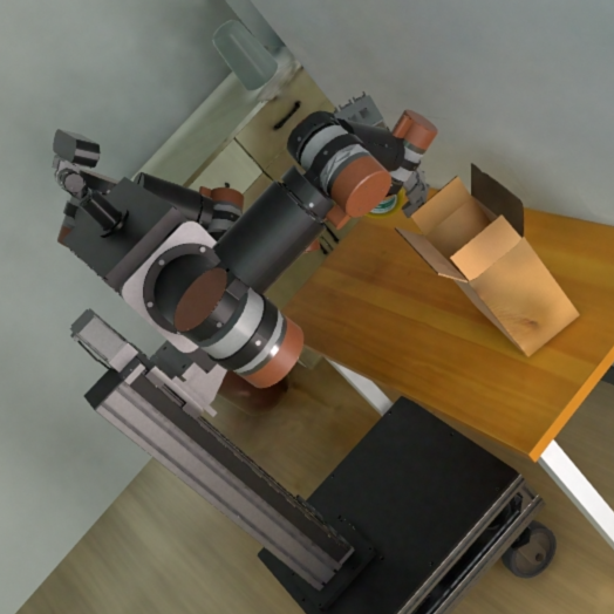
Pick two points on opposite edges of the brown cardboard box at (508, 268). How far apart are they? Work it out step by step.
Real size ≈ 35.1 cm
Edge pixels: (437, 192), (563, 328)
Size in pixels = √((563 - 437)² + (328 - 192)²) = 185 px
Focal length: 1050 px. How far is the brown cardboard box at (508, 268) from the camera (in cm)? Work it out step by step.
Depth = focal length · real size / size in pixels = 1050 · 35.1 / 185 = 199.2 cm
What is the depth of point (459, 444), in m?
2.517
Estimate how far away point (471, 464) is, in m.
2.452
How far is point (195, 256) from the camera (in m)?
1.850
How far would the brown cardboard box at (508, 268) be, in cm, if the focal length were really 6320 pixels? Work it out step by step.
Depth = focal length · real size / size in pixels = 6320 · 35.1 / 185 = 1199.1 cm
